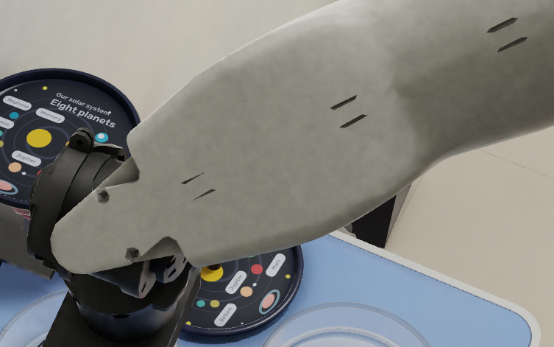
Which is nearer in depth, the spot at pixel column 374, row 173 or the spot at pixel column 505, row 236? Tell me briefly. -> I'd say the spot at pixel column 374, row 173.
So which is further, the spot at pixel column 224, row 117 or the spot at pixel column 486, row 272? Tell me briefly. -> The spot at pixel column 486, row 272 lies farther out.
So is the spot at pixel column 229, row 34 further from the camera than 3000 mm, would you say? -> no
Can you tell how far the spot at pixel column 159, row 153 is from the camera? Tell me briefly. -> I'd estimate 587 mm.
What distance separates the spot at pixel column 374, row 173 from the spot at pixel column 486, row 272? Tell me briefly. -> It comes to 1353 mm.
Could you estimate how far the spot at pixel column 519, row 43 is from the camera? Tell me briefly. -> The spot at pixel column 519, row 43 sits about 546 mm away.
Find the distance between the spot at pixel column 159, row 153 and the spot at pixel column 505, row 236. Tell me briefly. -> ~1408 mm
